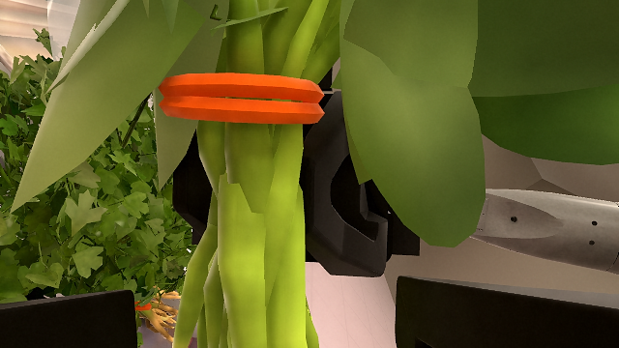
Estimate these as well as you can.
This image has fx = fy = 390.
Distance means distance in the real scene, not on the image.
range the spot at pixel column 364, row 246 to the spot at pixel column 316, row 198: 5 centimetres
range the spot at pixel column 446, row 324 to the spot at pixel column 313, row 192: 3 centimetres
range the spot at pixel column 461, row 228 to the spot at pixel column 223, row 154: 4 centimetres
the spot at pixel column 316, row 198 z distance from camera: 8 centimetres
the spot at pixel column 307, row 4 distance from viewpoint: 7 centimetres
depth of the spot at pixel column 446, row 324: 5 centimetres
